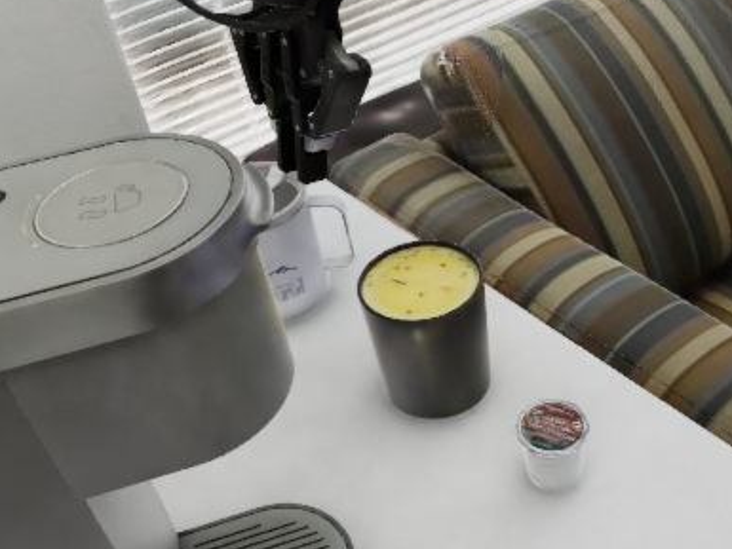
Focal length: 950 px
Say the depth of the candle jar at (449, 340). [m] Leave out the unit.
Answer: 0.640
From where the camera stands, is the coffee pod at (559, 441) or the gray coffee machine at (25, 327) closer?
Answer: gray coffee machine
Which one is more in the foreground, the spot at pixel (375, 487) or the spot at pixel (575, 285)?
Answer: spot at pixel (375, 487)
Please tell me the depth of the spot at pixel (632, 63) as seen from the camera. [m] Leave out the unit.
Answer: 1.039
